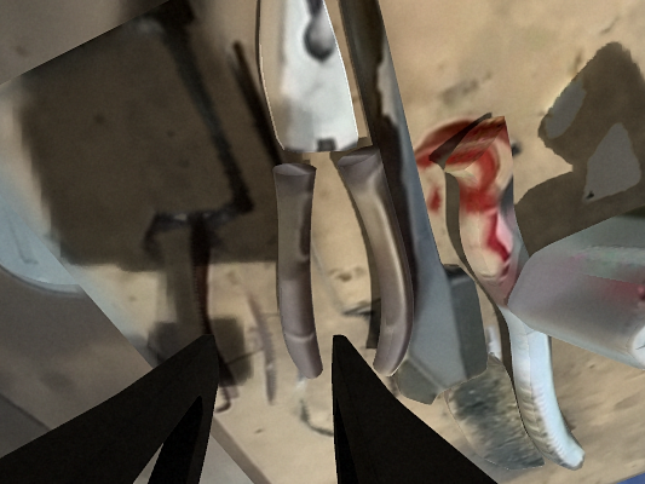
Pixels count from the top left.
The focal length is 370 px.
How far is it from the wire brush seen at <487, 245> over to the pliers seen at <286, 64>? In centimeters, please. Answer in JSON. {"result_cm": 11.4}
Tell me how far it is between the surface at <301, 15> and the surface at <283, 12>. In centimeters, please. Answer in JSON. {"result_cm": 0.6}
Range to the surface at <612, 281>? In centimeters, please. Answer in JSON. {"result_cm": 14.1}
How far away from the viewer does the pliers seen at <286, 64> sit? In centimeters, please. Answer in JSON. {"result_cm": 13.0}
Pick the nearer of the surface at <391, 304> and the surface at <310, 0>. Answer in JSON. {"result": "surface at <310, 0>"}
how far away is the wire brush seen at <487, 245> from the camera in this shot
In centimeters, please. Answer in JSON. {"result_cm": 16.8}
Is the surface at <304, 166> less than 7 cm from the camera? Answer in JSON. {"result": false}
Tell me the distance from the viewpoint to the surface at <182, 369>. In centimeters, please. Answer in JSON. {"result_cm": 7.0}
